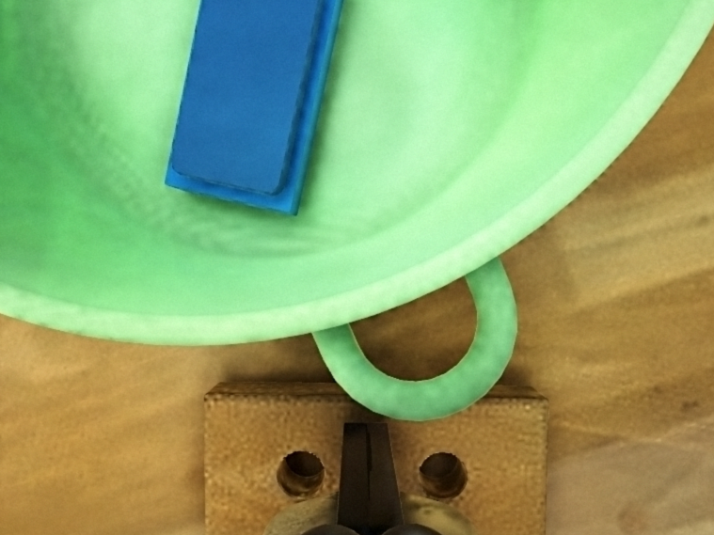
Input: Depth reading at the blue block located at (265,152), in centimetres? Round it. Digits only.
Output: 9
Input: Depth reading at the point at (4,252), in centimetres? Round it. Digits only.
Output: 6
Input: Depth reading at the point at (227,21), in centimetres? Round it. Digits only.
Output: 9
